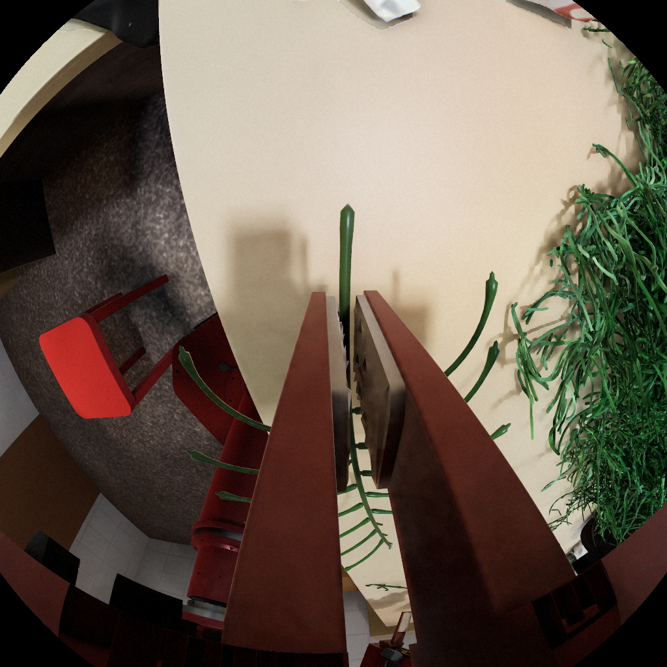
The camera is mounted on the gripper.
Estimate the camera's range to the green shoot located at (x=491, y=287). The z-distance from the camera to the green shoot located at (x=491, y=287) is 65 millimetres.
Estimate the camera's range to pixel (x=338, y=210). The z-distance from the camera to pixel (x=338, y=210) is 114 millimetres.
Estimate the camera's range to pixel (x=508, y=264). The z-distance from the camera to pixel (x=508, y=264) is 124 millimetres.
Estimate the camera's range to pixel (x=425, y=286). The z-distance from the camera to pixel (x=425, y=286) is 129 millimetres.
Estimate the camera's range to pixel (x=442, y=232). The z-distance from the camera to pixel (x=442, y=232) is 118 millimetres.
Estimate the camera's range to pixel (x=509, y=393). The z-distance from the camera to pixel (x=509, y=393) is 158 millimetres.
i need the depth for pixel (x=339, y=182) In camera coordinates, pixel (x=339, y=182) has a depth of 109 millimetres.
